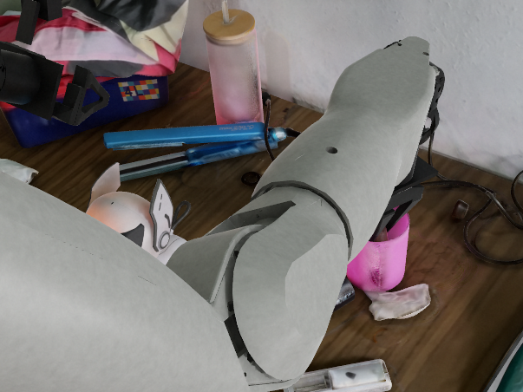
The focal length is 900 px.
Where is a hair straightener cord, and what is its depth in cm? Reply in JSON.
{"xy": [485, 189], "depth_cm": 125.1}
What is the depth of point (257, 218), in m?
0.699
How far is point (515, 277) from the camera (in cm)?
117.3
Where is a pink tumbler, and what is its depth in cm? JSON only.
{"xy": [232, 62], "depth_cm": 126.8}
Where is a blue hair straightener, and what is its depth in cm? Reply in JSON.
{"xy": [226, 143], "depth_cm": 134.6}
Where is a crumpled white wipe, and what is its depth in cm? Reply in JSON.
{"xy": [384, 308], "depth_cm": 111.9}
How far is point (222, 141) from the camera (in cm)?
135.0
